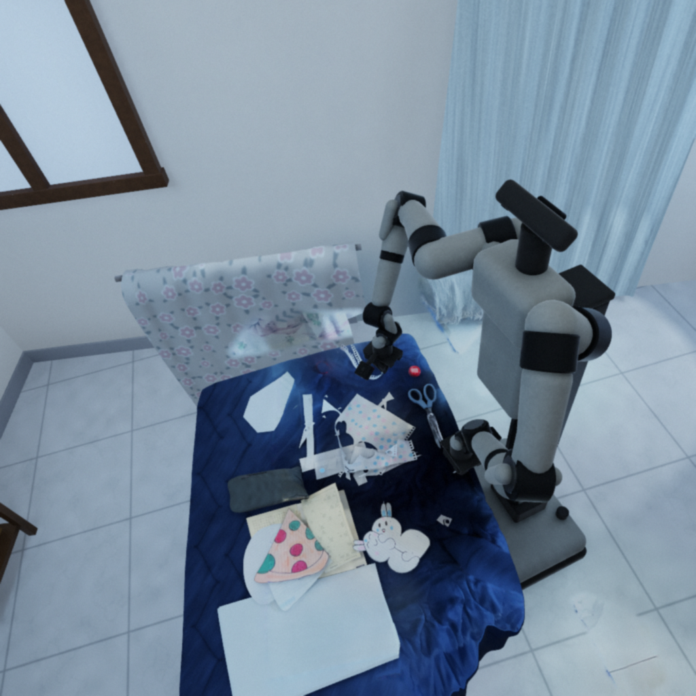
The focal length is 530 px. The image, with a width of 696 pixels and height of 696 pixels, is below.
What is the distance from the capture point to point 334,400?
1634mm

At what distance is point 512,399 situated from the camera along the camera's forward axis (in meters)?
1.20

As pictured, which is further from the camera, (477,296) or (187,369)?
(187,369)

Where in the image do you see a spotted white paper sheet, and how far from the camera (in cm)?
(373,429), 154.6 cm

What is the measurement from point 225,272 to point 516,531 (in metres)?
1.35

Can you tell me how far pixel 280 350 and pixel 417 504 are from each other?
0.98m

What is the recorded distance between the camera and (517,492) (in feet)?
2.88

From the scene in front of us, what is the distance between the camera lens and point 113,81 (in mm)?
1785

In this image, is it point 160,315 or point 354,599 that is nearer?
point 354,599

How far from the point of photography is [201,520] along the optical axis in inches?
56.35

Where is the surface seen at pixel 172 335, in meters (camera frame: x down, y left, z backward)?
(-0.049, 0.677, -2.044)

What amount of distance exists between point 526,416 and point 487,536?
0.59 m

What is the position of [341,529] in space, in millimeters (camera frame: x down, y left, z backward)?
(457, 16, -1326)

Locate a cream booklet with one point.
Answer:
(329, 515)

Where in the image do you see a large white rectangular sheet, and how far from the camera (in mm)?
(347, 639), 1166 mm

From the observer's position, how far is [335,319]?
78.86 inches

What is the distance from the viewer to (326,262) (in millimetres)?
1812

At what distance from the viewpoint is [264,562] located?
1325 millimetres

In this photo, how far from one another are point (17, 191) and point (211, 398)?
1.24 metres

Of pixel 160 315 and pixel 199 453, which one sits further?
pixel 160 315
